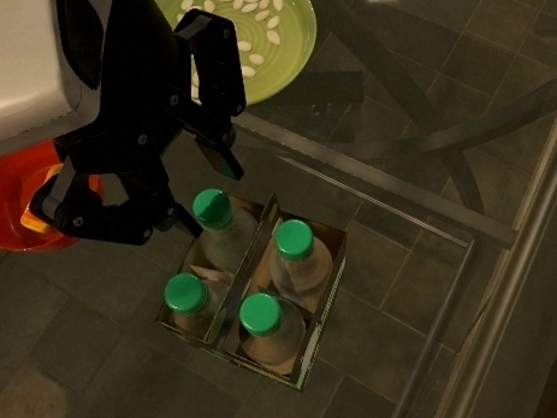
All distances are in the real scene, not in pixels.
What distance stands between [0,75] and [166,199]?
0.532 feet

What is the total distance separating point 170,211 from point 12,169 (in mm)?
328

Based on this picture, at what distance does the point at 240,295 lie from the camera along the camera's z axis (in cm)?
40.9

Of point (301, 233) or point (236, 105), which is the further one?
point (301, 233)

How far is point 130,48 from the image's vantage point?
0.235 metres

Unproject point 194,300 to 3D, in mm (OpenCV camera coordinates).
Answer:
(-53, 58, 376)

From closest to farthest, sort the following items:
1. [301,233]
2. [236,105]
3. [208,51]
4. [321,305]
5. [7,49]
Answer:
[7,49] < [208,51] < [236,105] < [301,233] < [321,305]

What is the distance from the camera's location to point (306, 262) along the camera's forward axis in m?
0.408

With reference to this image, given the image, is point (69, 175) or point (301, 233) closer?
point (69, 175)

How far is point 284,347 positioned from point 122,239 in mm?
156

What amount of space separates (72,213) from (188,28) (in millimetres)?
112

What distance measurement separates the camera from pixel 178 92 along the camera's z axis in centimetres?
29.5

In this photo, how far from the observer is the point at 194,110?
31.0cm

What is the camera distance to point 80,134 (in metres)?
0.257

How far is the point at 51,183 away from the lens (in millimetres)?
291

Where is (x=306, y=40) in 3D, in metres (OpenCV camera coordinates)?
(0.030, -0.182, 0.632)

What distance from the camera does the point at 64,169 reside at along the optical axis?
0.286m
